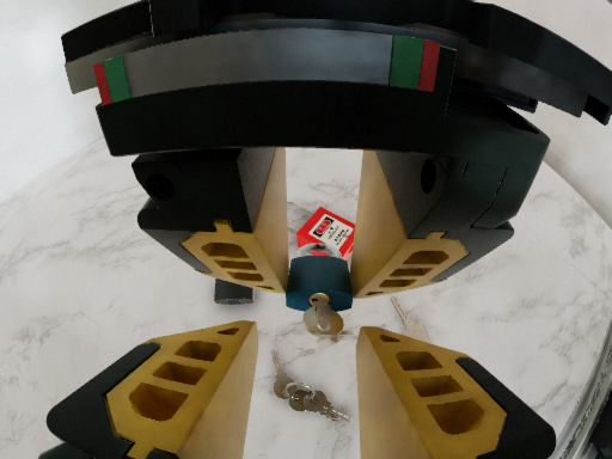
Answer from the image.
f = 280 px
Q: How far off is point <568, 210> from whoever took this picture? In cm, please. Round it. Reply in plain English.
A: I'd say 28 cm.
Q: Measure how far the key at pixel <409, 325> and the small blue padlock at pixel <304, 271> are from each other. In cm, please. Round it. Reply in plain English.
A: It comes to 14 cm.
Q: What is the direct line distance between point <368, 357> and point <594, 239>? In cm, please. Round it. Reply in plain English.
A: I get 46 cm.
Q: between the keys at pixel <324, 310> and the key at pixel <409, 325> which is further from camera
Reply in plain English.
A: The key sits farther back.
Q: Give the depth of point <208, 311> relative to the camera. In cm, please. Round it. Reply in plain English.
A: Approximately 21 cm.
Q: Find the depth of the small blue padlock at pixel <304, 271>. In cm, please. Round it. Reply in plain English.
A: Depth: 11 cm.
